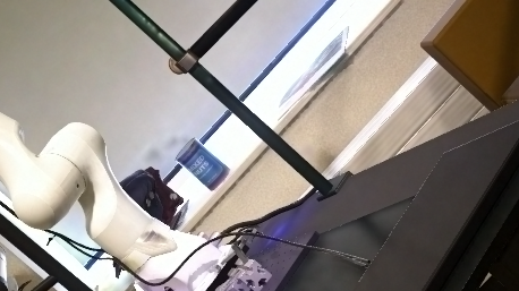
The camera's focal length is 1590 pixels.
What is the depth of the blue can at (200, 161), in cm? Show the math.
Physical span: about 12.4 cm
Endpoints: (183, 147), (222, 181)
Span in pixels = sqrt((222 - 183)^2 + (181 - 147)^2) = 52 px
Depth = focal length * physical span / span in pixels = 1590 * 12.4 / 52 = 379.2 cm
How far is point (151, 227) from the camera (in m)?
3.090
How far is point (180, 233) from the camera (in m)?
3.096
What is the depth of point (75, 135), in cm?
308.9
